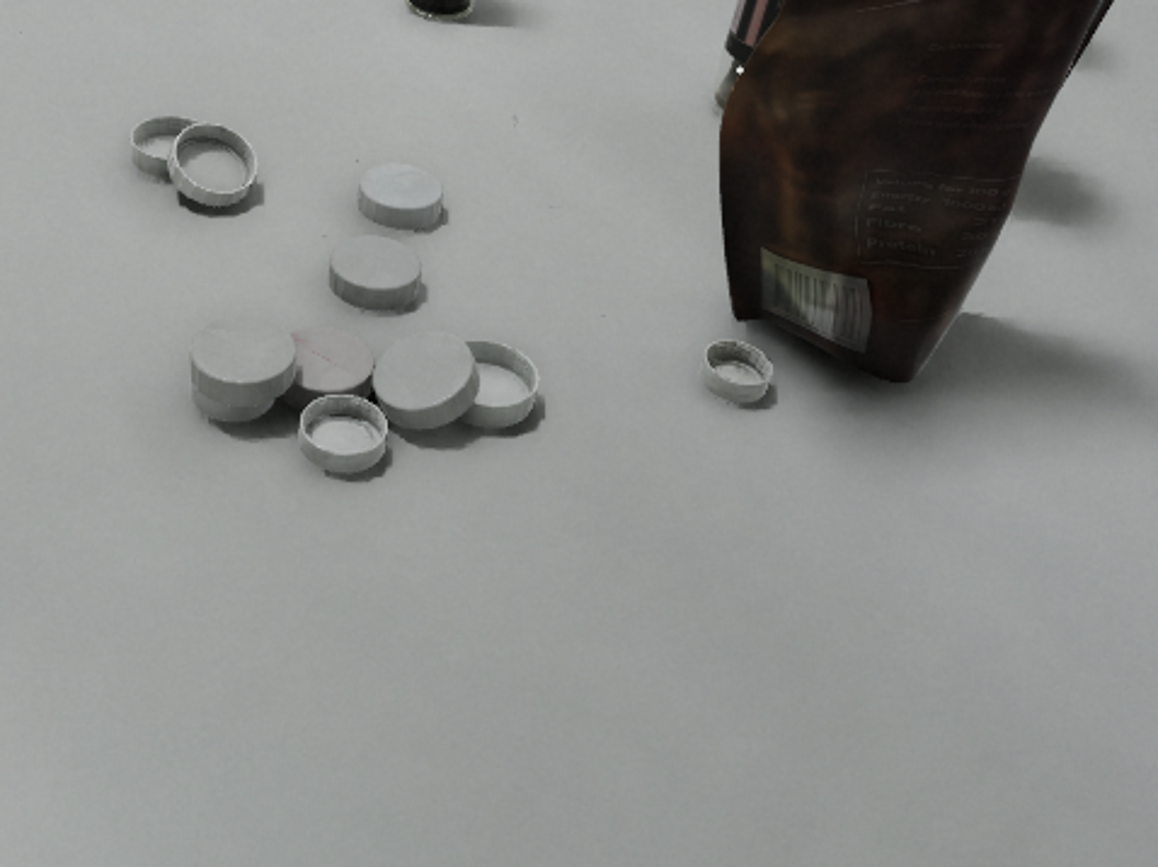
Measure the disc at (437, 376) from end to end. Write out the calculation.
Actual size ≈ 3.9 cm
Endpoints: (377, 397), (477, 363)
Size in pixels = √((477 − 377)² + (397 − 363)²) = 106 px
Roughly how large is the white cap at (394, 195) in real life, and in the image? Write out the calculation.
Actual size ≈ 3.8 cm
Endpoints: (358, 189), (440, 203)
Size in pixels = √((440 − 358)² + (203 − 189)²) = 83 px
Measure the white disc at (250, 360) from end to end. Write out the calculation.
Actual size ≈ 3.8 cm
Endpoints: (188, 360), (294, 360)
Size in pixels = 294 − 188 = 106 px
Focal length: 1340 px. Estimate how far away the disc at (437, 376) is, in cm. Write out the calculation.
Distance from the camera = focal length × actual size / size in pixels = 1340 × 3.9 / 106 = 49.3 cm
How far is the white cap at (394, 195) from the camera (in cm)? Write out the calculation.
Distance from the camera = focal length × actual size / size in pixels = 1340 × 3.8 / 83 = 61.3 cm
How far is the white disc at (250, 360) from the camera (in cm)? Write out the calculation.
Distance from the camera = focal length × actual size / size in pixels = 1340 × 3.8 / 106 = 48.0 cm
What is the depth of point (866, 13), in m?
0.470
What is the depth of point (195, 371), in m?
0.489
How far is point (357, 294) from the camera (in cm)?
55.7
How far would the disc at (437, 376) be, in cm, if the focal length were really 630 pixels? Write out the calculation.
Distance from the camera = focal length × actual size / size in pixels = 630 × 3.9 / 106 = 23.2 cm
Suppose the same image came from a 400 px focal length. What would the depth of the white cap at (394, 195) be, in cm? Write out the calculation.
Distance from the camera = focal length × actual size / size in pixels = 400 × 3.8 / 83 = 18.3 cm
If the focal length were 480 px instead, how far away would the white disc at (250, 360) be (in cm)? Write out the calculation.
Distance from the camera = focal length × actual size / size in pixels = 480 × 3.8 / 106 = 17.2 cm
